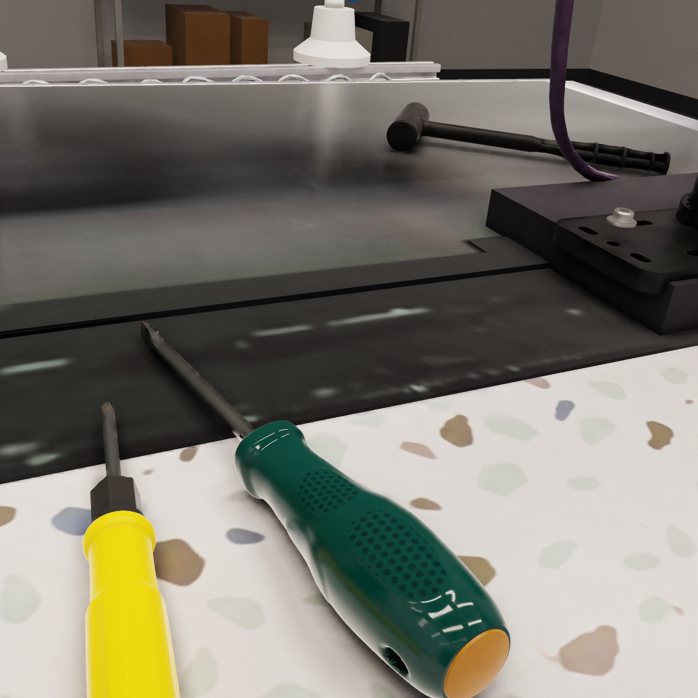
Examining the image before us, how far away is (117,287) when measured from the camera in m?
0.354

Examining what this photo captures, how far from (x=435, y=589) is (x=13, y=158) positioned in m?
0.434

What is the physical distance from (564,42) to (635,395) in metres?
0.182

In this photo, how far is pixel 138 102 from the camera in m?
0.662

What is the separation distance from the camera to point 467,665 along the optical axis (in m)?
0.169

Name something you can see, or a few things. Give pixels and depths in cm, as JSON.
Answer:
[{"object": "green screwdriver", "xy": [391, 546], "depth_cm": 18.6}, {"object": "black hammer", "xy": [408, 124], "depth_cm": 57.9}]

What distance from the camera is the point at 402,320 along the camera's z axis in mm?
352

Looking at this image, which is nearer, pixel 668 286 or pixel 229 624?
pixel 229 624

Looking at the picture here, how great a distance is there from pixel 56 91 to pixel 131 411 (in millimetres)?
493

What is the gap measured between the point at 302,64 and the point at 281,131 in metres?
0.555

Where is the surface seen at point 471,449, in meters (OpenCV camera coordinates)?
(0.041, 0.034, 0.274)

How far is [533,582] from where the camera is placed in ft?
0.724

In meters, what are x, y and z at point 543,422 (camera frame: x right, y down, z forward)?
(0.070, 0.027, 0.292)

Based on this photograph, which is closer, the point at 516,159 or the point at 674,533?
the point at 674,533

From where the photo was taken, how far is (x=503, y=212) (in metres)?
0.447

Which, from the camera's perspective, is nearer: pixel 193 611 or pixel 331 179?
pixel 193 611

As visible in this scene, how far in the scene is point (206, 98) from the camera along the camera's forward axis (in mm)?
697

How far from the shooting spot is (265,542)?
226 mm
